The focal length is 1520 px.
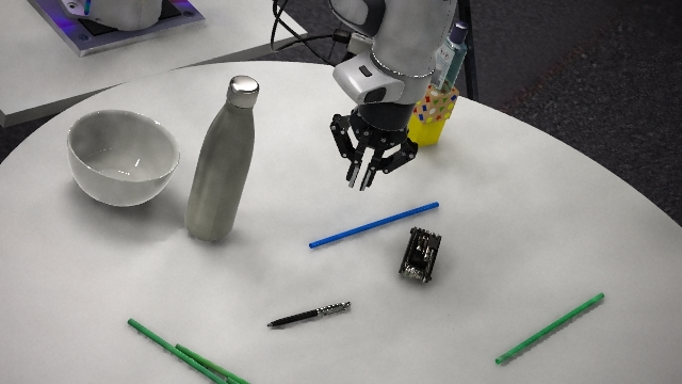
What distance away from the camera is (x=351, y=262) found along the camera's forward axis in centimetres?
213.2

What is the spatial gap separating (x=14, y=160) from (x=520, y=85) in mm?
2107

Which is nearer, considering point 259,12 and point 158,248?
point 158,248

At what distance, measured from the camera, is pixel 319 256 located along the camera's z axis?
83.62 inches

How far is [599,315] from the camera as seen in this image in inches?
86.33

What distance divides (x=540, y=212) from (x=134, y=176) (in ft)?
2.088

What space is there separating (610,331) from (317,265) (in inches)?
17.11

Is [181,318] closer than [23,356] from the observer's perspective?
No

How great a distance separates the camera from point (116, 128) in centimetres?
212.8

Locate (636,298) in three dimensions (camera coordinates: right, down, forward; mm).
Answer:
(438, 157, 2246)

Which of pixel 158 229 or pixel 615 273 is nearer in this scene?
pixel 158 229

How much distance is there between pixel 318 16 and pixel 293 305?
2.029m

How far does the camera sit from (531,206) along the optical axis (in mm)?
2346

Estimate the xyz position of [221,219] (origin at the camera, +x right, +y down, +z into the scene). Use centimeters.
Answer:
(-16.2, 3.7, 205.0)

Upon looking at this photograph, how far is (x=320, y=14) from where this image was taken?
398.0cm

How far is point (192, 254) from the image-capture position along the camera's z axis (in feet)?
6.748

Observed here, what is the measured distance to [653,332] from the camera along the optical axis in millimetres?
2197
